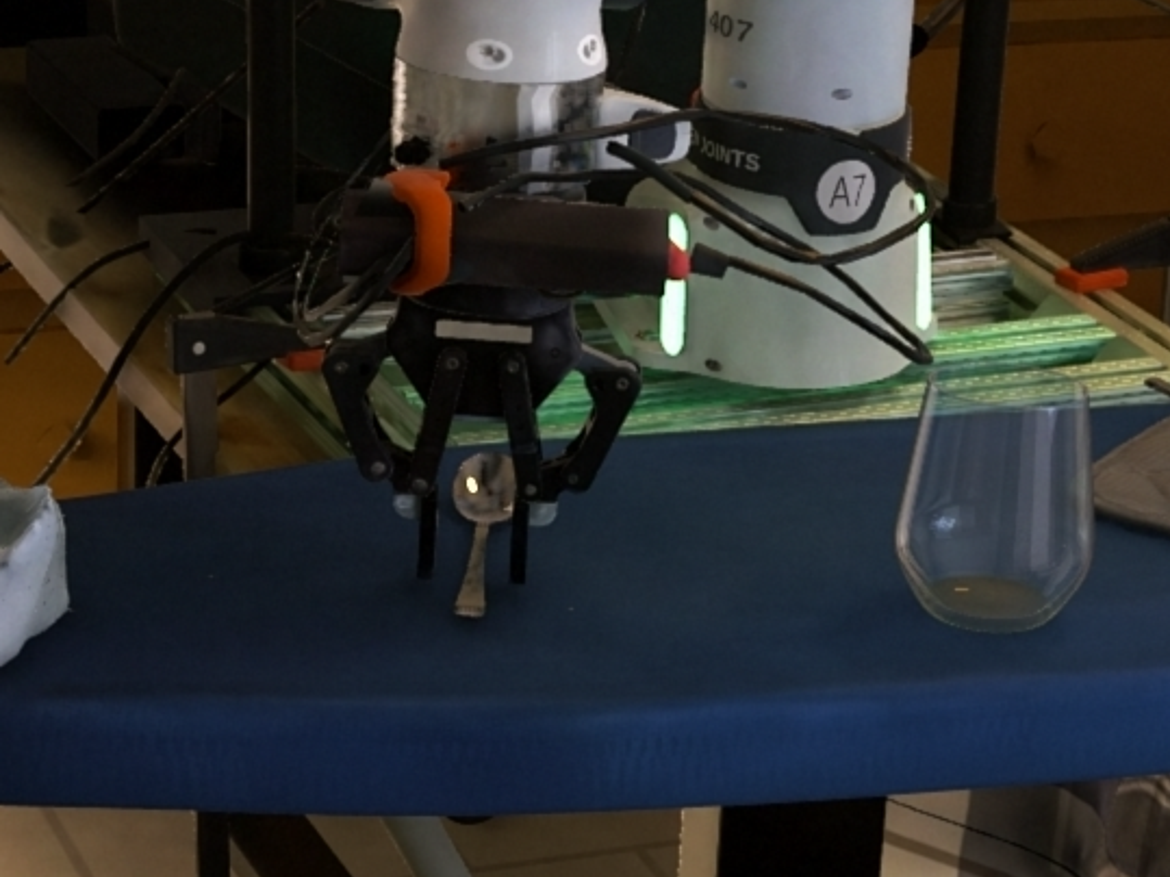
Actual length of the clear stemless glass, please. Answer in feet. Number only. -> 0.4
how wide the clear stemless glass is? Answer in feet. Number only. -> 0.3
